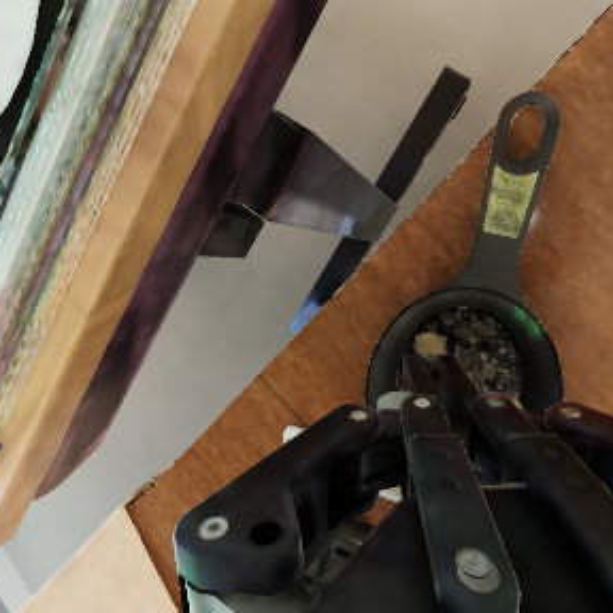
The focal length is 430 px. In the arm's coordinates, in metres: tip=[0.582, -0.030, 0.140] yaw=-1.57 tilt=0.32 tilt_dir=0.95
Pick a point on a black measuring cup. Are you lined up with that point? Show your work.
Black measuring cup: at (490, 267)
Going straight down, the gripper lands at: (433, 355)
Gap right in the picture: about 0.024 m
Gap up in the picture: about 0.042 m
Picture right, in the arm's axes = (cos(yaw), sin(yaw)) = (cos(-1.57), sin(-1.57)) = (0.001, -1.000)
Picture up, in the arm's axes = (-sin(yaw), cos(yaw)) = (1.000, 0.001)
Move = gap right * picture right + gap up * picture up = 0.024 * (0.001, -1.000) + 0.042 * (1.000, 0.001) = (0.042, -0.024) m
New position = tip + move = (0.582, -0.030) + (0.042, -0.024) = (0.624, -0.054) m
Distance to move = sqrt(0.042^2 + (-0.024)^2) = 0.048 m
Lined up (within 0.02 m)? 0.048 >= 0.02, so no
